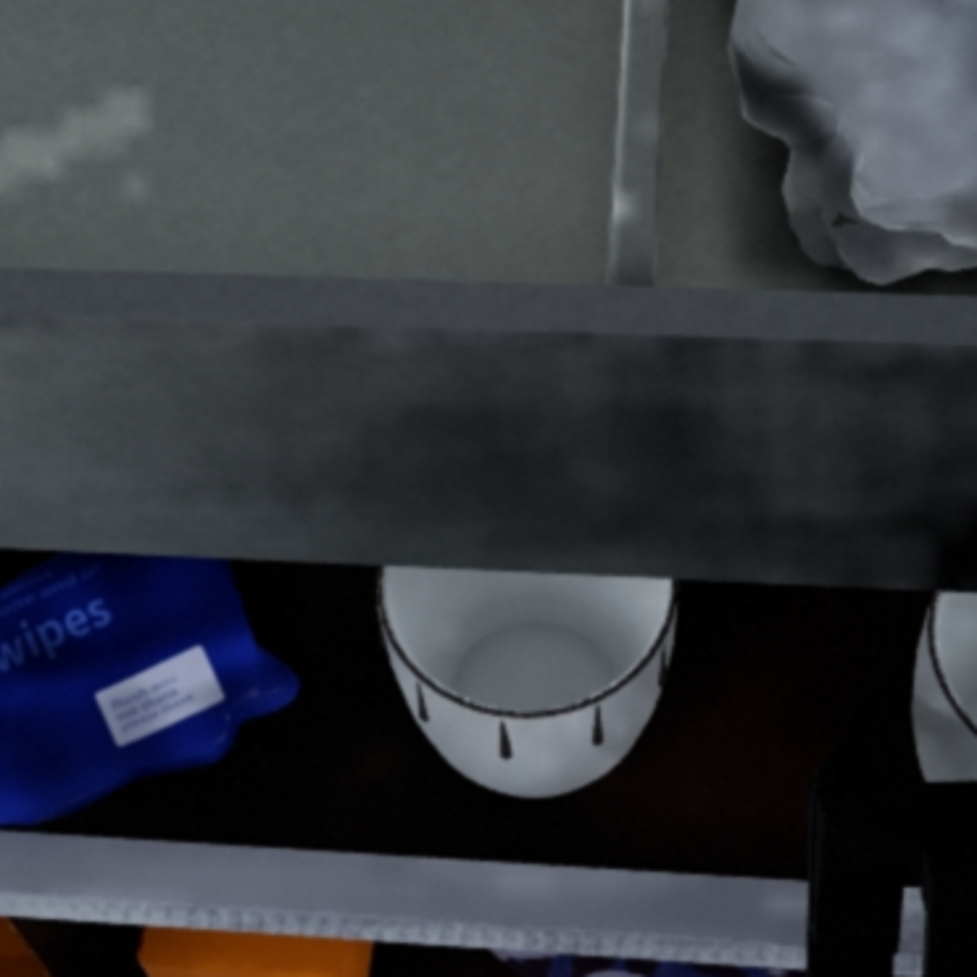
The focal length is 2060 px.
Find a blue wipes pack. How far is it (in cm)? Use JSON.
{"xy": [146, 635], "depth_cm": 61.1}
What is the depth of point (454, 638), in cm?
60.9
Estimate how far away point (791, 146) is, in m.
0.412
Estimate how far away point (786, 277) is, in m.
0.407
